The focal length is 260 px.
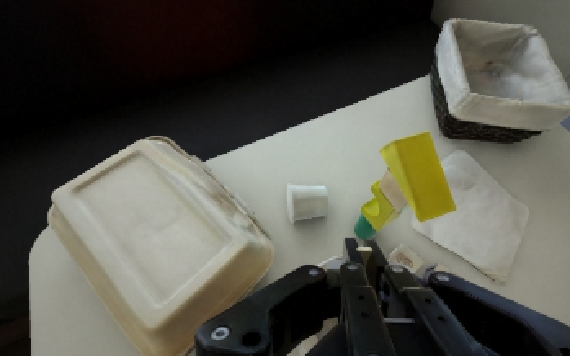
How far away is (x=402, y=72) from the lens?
32.25 inches

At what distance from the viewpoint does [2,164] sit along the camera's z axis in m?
0.752

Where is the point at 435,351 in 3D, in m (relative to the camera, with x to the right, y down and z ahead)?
(0.043, 0.049, 0.066)

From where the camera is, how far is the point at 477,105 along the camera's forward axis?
29.9 centimetres

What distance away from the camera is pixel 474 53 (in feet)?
1.337

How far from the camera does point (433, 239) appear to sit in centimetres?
30.0

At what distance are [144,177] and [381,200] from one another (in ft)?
0.810

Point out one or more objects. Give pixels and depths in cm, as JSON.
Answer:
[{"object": "basket", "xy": [471, 66], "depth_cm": 42.6}, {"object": "small white container", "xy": [312, 204], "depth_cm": 30.1}, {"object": "white napkin", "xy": [464, 159], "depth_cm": 35.4}, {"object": "yellow roof block", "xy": [417, 180], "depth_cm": 16.7}, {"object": "takeout container", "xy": [173, 226], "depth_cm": 26.2}]

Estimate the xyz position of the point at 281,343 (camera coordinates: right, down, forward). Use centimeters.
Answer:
(0.0, 6.3, 9.6)

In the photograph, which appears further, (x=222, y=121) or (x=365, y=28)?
(x=365, y=28)

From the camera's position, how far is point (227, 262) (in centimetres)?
23.7

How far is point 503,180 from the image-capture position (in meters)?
0.333

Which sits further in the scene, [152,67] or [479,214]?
[152,67]

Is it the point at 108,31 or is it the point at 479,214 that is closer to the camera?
the point at 479,214

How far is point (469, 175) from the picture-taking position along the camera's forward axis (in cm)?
33.9

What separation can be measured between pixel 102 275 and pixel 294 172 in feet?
0.776

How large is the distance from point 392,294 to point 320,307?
0.032 metres

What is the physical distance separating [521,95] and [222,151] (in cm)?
63.7
